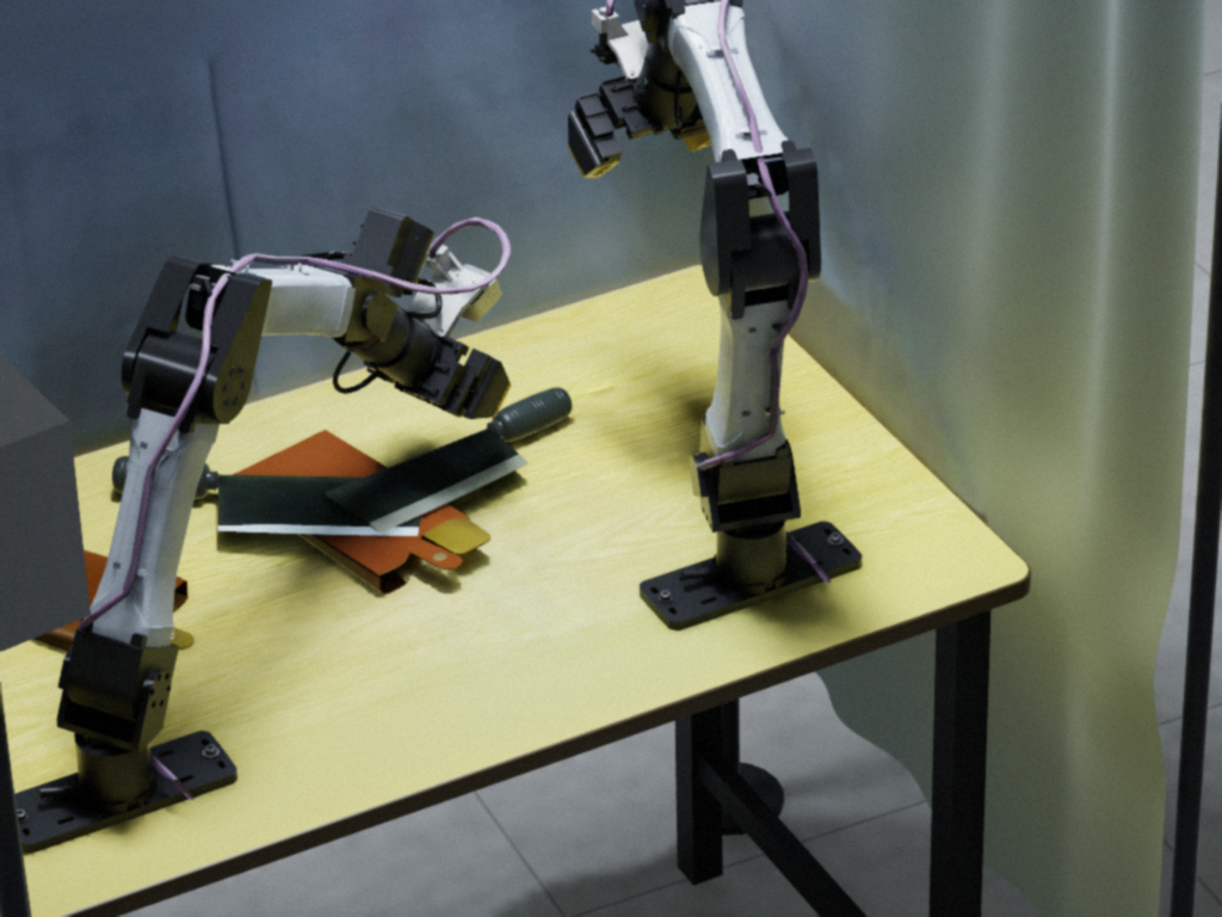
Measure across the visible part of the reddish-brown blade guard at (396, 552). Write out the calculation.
Real size ≈ 13.9 cm
Edges: (340, 564), (490, 533)
Size in the image = √((490 − 340)² + (564 − 533)²) = 153 px
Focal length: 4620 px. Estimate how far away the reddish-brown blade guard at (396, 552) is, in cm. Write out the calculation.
Distance = focal length × real size / size in the image = 4620 × 13.9 / 153 = 419.7 cm
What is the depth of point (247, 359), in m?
3.862
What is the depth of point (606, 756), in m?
5.153
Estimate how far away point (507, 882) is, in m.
4.979
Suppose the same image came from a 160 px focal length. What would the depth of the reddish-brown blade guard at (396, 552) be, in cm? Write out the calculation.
Distance = focal length × real size / size in the image = 160 × 13.9 / 153 = 14.5 cm
